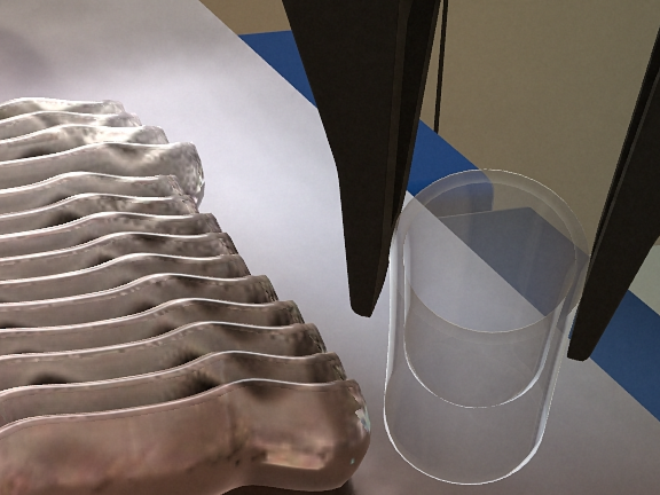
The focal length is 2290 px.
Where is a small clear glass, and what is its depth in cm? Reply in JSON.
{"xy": [487, 340], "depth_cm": 34.1}
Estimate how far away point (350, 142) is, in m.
0.353
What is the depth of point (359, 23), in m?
0.334
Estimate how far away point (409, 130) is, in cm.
38.2
